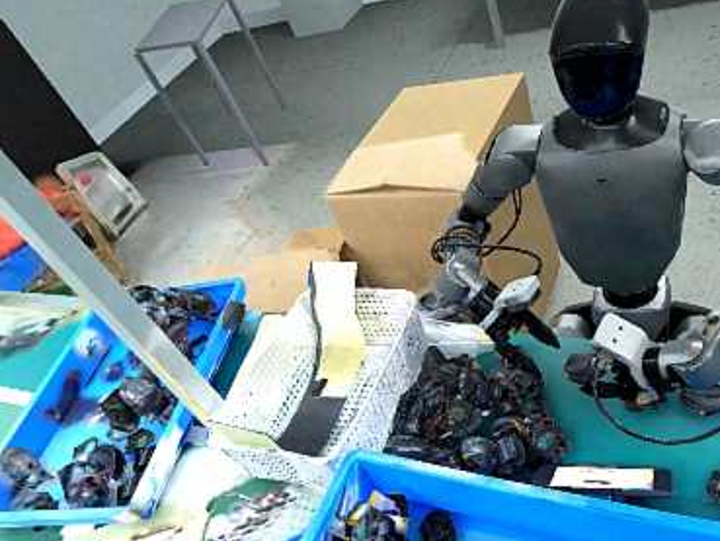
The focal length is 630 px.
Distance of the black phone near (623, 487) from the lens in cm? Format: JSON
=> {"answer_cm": 75.2}
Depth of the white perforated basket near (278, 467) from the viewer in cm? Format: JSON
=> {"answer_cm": 102.0}
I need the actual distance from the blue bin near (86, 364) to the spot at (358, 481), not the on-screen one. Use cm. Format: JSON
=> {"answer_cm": 85.7}
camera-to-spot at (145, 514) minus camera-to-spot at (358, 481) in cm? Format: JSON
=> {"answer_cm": 20.5}
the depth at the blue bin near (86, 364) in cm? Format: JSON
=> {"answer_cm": 151.2}
